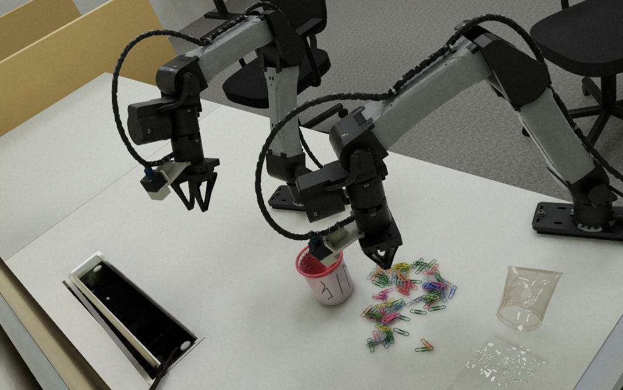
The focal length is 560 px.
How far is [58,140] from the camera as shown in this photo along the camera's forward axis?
2203 millimetres

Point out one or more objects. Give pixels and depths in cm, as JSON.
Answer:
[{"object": "clear plastic bag", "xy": [531, 289], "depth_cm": 91.3}]

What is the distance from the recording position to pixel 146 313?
1332 mm

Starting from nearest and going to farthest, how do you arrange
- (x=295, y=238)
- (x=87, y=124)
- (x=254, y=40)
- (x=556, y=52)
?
1. (x=295, y=238)
2. (x=254, y=40)
3. (x=556, y=52)
4. (x=87, y=124)

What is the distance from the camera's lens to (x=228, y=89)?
270.3 centimetres

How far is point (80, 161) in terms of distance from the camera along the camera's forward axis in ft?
6.484

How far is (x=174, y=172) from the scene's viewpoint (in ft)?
3.378

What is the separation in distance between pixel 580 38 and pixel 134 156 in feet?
5.720

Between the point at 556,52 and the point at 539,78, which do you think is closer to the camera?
the point at 539,78

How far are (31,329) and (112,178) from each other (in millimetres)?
868

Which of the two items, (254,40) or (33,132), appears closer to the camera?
(254,40)

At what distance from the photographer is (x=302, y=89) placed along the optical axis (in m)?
2.549

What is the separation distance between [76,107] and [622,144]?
2.280 m

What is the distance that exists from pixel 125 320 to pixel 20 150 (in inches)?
49.73

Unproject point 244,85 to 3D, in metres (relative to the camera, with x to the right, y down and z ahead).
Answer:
(-0.323, -0.525, 2.681)

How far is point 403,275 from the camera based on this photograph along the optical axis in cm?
106.5

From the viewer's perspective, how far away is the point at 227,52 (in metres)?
1.066

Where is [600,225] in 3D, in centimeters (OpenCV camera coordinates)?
(50.6, 5.3, 97.8)
